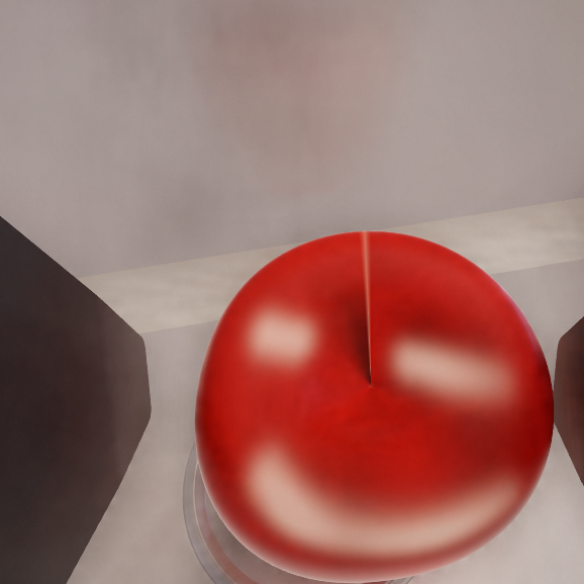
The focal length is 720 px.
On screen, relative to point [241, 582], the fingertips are higher.
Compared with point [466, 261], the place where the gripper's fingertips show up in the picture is lower.
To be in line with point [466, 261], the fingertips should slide 1.5 cm to the right.
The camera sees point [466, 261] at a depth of 9.5 cm.
